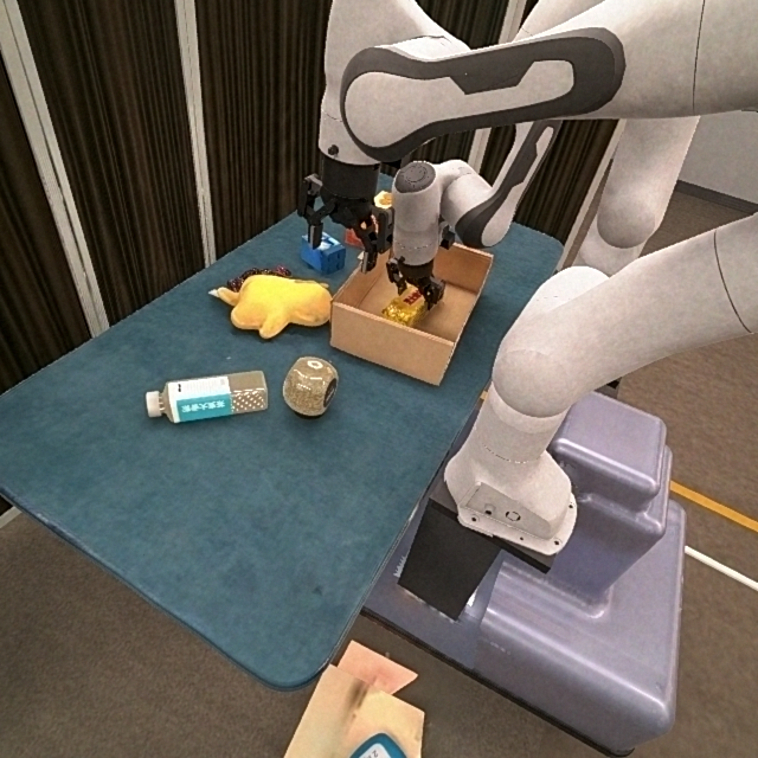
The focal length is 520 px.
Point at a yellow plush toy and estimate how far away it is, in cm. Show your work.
Location: (257, 291)
Opposite edges: (231, 314), (326, 290)
Apparent span = √((326 − 231)² + (314 − 290)²) = 98 px
Physical span ≈ 20.2 cm
Depth = focal length × physical span / apparent span = 520 × 20.2 / 98 = 107.2 cm
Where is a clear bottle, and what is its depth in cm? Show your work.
Location: (194, 394)
Opposite edges: (158, 403), (266, 388)
Apparent span = √((266 − 158)² + (403 − 388)²) = 109 px
Physical span ≈ 18.1 cm
Depth = focal length × physical span / apparent span = 520 × 18.1 / 109 = 86.3 cm
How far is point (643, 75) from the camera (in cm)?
41.8
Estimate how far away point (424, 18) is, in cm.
54.0
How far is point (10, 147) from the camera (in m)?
1.027
